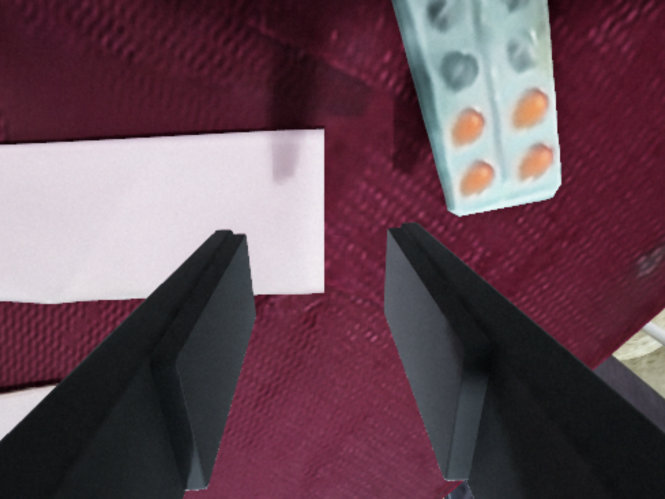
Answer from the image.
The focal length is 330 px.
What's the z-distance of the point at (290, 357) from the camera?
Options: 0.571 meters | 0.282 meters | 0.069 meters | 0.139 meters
0.139 meters
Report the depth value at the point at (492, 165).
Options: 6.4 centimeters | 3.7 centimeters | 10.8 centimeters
10.8 centimeters
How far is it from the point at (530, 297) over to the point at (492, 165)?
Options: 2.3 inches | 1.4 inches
2.3 inches
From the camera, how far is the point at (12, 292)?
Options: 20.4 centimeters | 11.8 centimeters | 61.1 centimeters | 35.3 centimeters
11.8 centimeters
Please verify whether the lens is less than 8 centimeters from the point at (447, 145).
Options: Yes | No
No
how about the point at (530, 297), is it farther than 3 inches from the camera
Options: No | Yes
Yes
